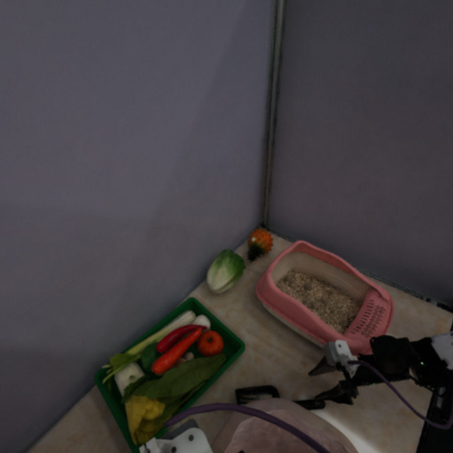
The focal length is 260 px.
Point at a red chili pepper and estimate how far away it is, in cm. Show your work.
Location: (178, 334)
Edges: (155, 348), (197, 325)
Size in pixels = √((197 - 155)² + (348 - 325)²) = 48 px
True size ≈ 14.0 cm
Distance from the camera = focal length · true size / size in pixels = 260 · 14.0 / 48 = 75.8 cm
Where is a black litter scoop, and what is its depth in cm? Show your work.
Location: (247, 391)
Edges: (236, 397), (277, 390)
Size in pixels = √((277 - 236)² + (397 - 390)²) = 42 px
True size ≈ 11.1 cm
Distance from the camera = focal length · true size / size in pixels = 260 · 11.1 / 42 = 68.7 cm
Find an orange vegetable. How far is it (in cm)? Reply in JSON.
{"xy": [158, 369], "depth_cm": 68.4}
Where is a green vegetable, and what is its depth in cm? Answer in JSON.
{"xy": [200, 371], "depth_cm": 68.4}
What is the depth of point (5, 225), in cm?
45.3
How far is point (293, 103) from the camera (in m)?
0.854
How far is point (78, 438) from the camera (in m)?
0.680
